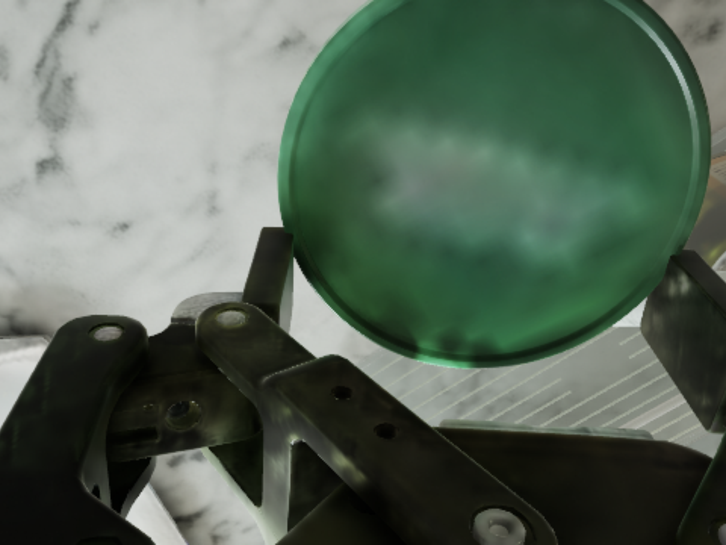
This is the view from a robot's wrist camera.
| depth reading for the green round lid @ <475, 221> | 0.154 metres |
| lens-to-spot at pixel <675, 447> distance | 0.101 metres |
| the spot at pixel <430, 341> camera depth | 0.168 metres |
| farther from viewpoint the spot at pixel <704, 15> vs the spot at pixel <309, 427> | the spot at pixel <704, 15> |
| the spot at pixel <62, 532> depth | 0.076 metres |
